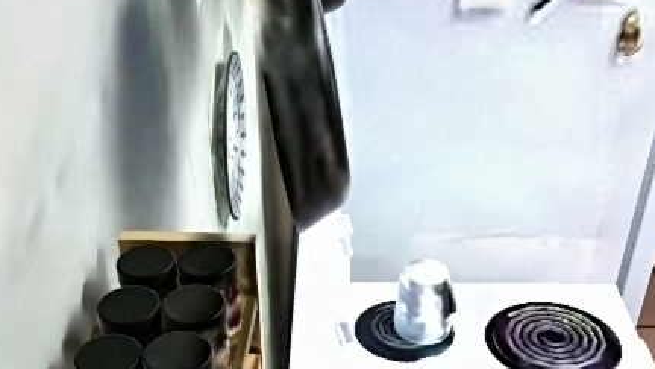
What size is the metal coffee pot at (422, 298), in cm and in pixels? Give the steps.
Physical size ≈ 15.8 cm
Edge pixels: (420, 344), (433, 259)
Size in the image = √((433 - 420)² + (344 - 259)²) = 86 px
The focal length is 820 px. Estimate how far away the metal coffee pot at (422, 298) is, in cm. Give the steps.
Depth = focal length · physical size / size in the image = 820 · 15.8 / 86 = 150.7 cm
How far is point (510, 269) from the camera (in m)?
1.895
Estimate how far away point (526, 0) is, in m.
1.534
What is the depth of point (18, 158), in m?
0.443
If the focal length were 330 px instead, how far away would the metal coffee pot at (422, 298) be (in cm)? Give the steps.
Depth = focal length · physical size / size in the image = 330 · 15.8 / 86 = 60.6 cm
